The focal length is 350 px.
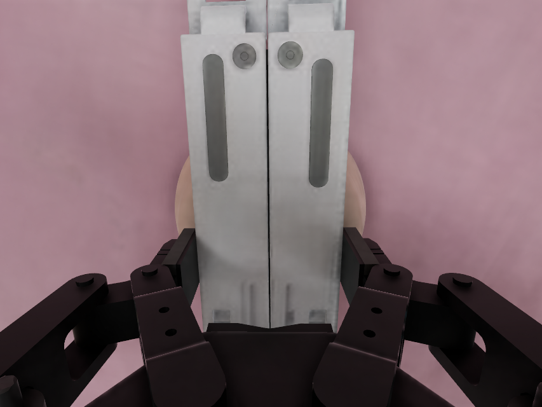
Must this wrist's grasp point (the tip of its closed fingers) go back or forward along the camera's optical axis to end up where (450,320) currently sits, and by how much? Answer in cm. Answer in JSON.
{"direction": "back", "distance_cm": 5.2}

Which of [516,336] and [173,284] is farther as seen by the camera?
[173,284]

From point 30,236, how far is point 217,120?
0.174m

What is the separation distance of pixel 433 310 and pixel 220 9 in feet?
0.385

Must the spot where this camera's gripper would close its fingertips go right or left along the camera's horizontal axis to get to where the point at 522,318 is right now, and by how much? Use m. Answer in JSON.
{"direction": "right", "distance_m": 0.062}

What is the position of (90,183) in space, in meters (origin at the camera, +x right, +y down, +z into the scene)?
(-0.112, -0.012, 0.211)

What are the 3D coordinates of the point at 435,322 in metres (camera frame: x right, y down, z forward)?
(0.048, 0.034, 0.103)

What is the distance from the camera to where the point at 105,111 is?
19.8 centimetres

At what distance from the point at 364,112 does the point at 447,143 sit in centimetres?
5.2

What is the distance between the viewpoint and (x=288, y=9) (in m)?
0.118

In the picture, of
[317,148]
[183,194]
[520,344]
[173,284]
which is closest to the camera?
[520,344]

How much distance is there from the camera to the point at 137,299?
86 mm

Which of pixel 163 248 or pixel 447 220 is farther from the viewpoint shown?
pixel 447 220

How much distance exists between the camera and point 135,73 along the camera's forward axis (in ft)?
0.627

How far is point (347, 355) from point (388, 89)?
0.546 ft

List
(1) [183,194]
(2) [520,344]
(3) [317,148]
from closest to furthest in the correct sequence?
(2) [520,344] → (3) [317,148] → (1) [183,194]

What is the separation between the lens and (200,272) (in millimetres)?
146

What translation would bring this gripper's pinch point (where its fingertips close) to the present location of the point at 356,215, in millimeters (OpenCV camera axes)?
(42, -14, 17)

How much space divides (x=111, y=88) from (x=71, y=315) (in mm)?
147

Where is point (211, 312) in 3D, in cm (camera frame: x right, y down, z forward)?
(-2.6, 4.8, 15.2)

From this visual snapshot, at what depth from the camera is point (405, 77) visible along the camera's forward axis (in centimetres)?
19.3

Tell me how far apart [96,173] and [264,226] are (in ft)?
0.421

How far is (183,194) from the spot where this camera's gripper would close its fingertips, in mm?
54

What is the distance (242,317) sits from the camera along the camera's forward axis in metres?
0.153

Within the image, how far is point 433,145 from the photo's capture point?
20.4 centimetres

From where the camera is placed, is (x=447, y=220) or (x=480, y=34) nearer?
(x=480, y=34)

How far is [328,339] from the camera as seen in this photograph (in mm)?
81
